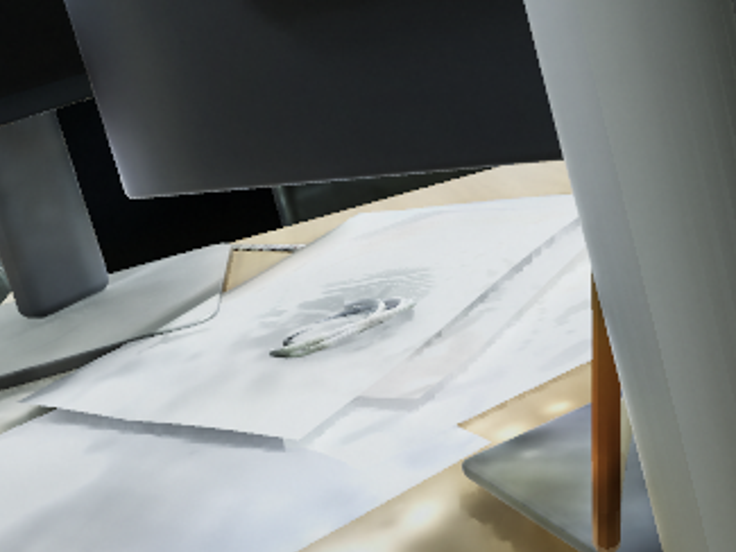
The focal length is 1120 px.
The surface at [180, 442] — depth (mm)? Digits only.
500
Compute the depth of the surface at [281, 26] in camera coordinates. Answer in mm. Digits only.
301
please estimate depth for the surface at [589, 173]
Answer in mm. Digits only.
211
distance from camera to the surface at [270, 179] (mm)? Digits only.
328
